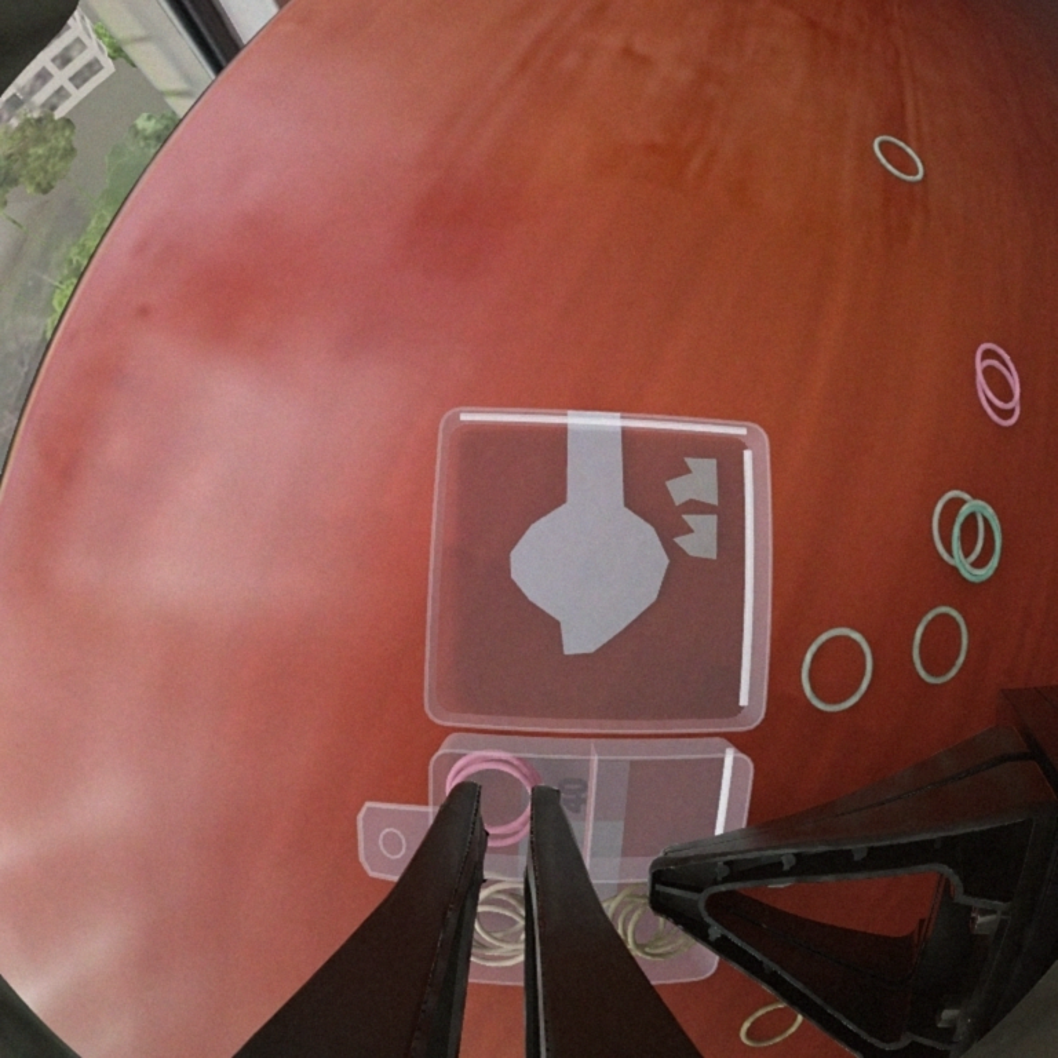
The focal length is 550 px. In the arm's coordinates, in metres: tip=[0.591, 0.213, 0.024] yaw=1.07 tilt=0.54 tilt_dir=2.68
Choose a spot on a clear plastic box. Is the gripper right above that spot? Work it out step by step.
Clear plastic box: at (617, 605)
Going straight down, the gripper lands at: (512, 767)
Offset right in the image ≈ 0.020 m
Offset up in the image ≈ 0.038 m
Image right, in the arm's axes = (cos(yaw), sin(yaw)) = (cos(1.07), sin(1.07)) = (0.480, 0.877)
Image up, in the arm's axes = (-sin(yaw), cos(yaw)) = (-0.877, 0.480)
Move = offset right · image right + offset up · image up = 0.020 · (0.480, 0.877) + 0.038 · (-0.877, 0.480) = (-0.024, 0.036) m
New position = tip + move = (0.591, 0.213) + (-0.024, 0.036) = (0.567, 0.249) m
Distance to move = √((-0.024)² + 0.036²) = 0.043 m
Lined up (within 0.02 m)? 0.043 ≥ 0.02, so no
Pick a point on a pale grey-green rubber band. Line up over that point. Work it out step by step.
Pale grey-green rubber band: at (839, 630)
Going straight down, the gripper lands at: (512, 767)
Offset right in the image ≈ 0.075 m
Offset up in the image ≈ 0.033 m
Image right, in the arm's axes = (cos(yaw), sin(yaw)) = (cos(1.07), sin(1.07)) = (0.480, 0.877)
Image up, in the arm's axes = (-sin(yaw), cos(yaw)) = (-0.877, 0.480)
Move = offset right · image right + offset up · image up = 0.075 · (0.480, 0.877) + 0.033 · (-0.877, 0.480) = (0.007, 0.082) m
New position = tip + move = (0.591, 0.213) + (0.007, 0.082) = (0.598, 0.295) m
Distance to move = √(0.007² + 0.082²) = 0.082 m
Lined up to begin with (within 0.02 m)? 0.082 ≥ 0.02, so no
